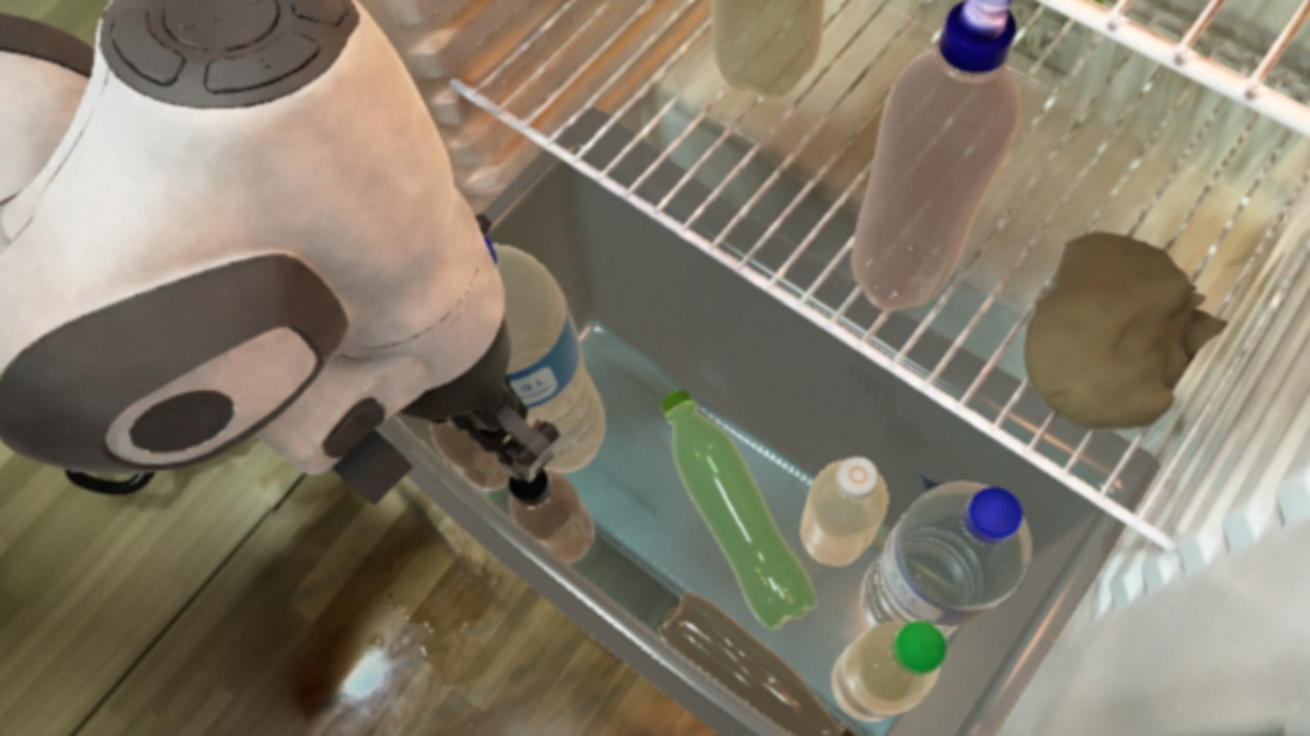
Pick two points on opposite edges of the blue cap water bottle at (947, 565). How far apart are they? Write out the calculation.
Physical span ≈ 8.5 cm
Endpoints: (889, 535), (1009, 597)
Apparent span = √((1009 − 889)² + (597 − 535)²) = 135 px
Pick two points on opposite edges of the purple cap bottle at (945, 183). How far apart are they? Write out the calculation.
Physical span ≈ 5.4 cm
Endpoints: (873, 166), (987, 193)
Apparent span = √((987 − 873)² + (193 − 166)²) = 117 px
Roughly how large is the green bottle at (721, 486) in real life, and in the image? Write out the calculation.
Physical span ≈ 21.9 cm
Endpoints: (677, 405), (794, 619)
Apparent span = √((794 − 677)² + (619 − 405)²) = 244 px
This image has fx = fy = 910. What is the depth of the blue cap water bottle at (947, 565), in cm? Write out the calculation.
Distance = focal length × physical span ÷ apparent span = 910 × 8.5 ÷ 135 = 57.3 cm
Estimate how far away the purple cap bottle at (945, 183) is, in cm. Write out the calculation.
Distance = focal length × physical span ÷ apparent span = 910 × 5.4 ÷ 117 = 42.0 cm
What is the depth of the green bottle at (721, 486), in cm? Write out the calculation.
Distance = focal length × physical span ÷ apparent span = 910 × 21.9 ÷ 244 = 81.7 cm
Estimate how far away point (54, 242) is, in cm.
26.8
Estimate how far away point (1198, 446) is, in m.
0.551
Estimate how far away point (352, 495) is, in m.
0.969
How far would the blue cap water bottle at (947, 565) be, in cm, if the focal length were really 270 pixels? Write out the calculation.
Distance = focal length × physical span ÷ apparent span = 270 × 8.5 ÷ 135 = 17.0 cm
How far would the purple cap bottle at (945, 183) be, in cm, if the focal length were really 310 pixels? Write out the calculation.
Distance = focal length × physical span ÷ apparent span = 310 × 5.4 ÷ 117 = 14.3 cm
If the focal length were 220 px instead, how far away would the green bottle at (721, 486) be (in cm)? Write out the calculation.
Distance = focal length × physical span ÷ apparent span = 220 × 21.9 ÷ 244 = 19.7 cm
